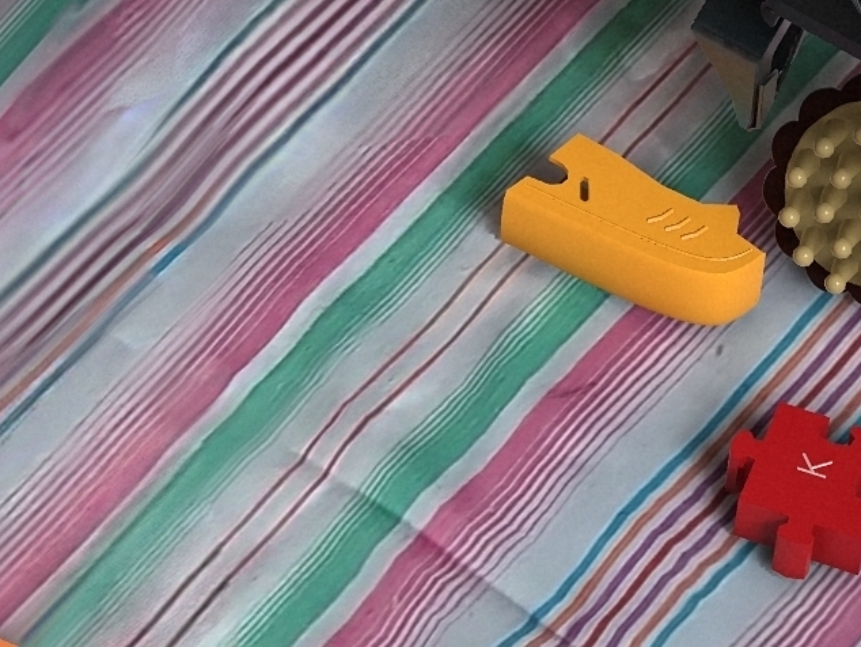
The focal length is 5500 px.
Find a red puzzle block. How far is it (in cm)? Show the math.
Position in the image: (816, 498)
Edge pixels: (778, 573), (827, 417)
Size in the image = √((827 − 778)² + (573 − 417)²) = 164 px
Actual size ≈ 4.6 cm
Distance from the camera = focal length × actual size / size in the image = 5500 × 4.6 / 164 = 154.3 cm
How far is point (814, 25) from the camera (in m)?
1.42
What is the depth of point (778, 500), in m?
1.48
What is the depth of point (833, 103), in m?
1.52
